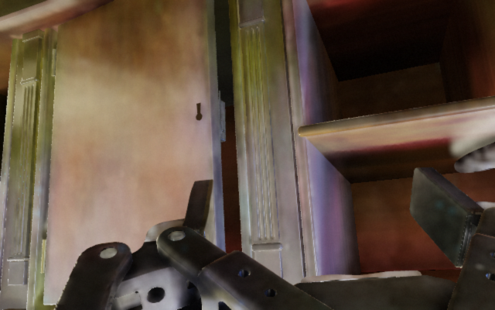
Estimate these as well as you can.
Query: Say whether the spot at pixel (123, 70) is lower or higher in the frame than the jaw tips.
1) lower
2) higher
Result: 2) higher
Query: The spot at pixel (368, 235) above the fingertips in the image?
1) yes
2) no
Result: 2) no
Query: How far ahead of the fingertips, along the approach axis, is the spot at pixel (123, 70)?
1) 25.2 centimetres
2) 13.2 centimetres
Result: 2) 13.2 centimetres
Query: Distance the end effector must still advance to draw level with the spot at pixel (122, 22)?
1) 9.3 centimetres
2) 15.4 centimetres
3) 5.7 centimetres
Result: 2) 15.4 centimetres
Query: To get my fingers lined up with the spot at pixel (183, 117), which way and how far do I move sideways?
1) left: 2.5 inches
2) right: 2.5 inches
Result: 1) left: 2.5 inches
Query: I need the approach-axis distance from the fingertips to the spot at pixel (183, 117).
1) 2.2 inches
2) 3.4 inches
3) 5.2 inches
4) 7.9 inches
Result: 2) 3.4 inches
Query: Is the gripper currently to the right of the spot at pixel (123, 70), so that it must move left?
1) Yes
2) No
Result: 1) Yes
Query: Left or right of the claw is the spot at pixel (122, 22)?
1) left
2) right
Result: 1) left
